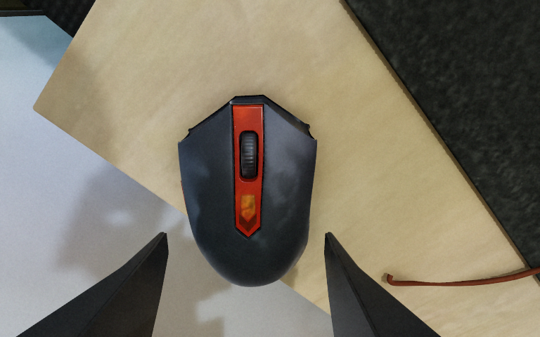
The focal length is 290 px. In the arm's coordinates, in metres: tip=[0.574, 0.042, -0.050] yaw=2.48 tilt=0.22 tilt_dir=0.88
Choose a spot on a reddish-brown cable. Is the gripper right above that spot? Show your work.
Reddish-brown cable: at (531, 270)
Where the gripper would land: (251, 198)
Offset right in the picture ≈ 0.181 m
Offset up in the picture ≈ -0.053 m
Picture right, in the arm's axes = (cos(yaw), sin(yaw)) = (cos(2.48), sin(2.48)) = (-0.789, 0.614)
Picture up, in the arm's axes = (-sin(yaw), cos(yaw)) = (-0.614, -0.789)
Move = offset right × picture right + offset up × picture up = 0.181 × (-0.789, 0.614) + (-0.053) × (-0.614, -0.789) = (-0.110, 0.153) m
Target = tip + move = (0.574, 0.042) + (-0.110, 0.153) = (0.464, 0.195) m
Length of the move = √((-0.110)² + 0.153²) = 0.188 m
Lined up (within 0.02 m)? 0.188 ≥ 0.02, so no
